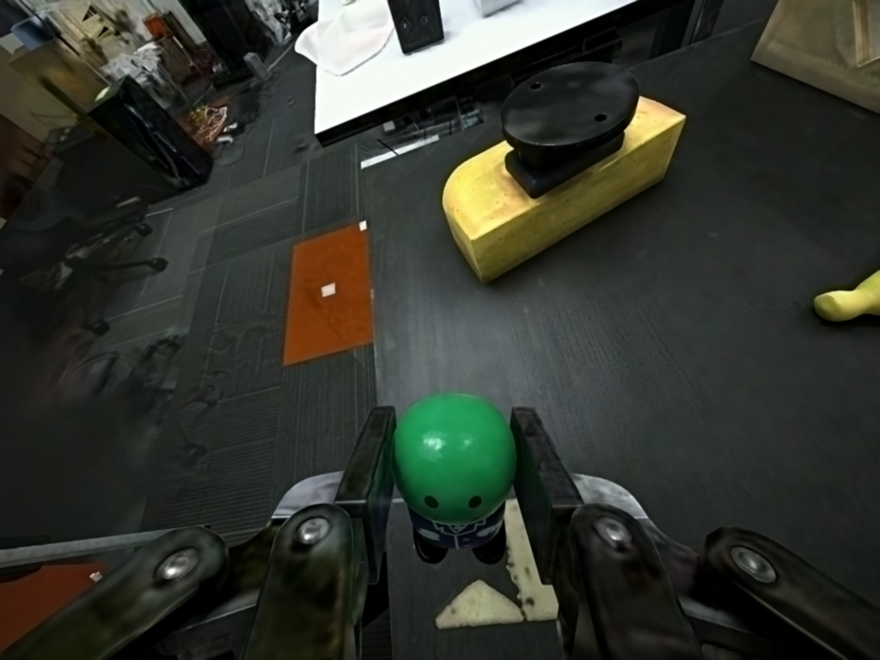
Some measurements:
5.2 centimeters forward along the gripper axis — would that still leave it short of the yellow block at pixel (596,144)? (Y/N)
Y.
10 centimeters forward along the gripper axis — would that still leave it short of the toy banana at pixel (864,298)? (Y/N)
N.
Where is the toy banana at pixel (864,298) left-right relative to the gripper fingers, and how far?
Right: 0.197 meters.
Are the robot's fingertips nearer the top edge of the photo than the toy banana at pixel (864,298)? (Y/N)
N.
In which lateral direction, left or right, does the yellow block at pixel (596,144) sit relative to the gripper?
Right.
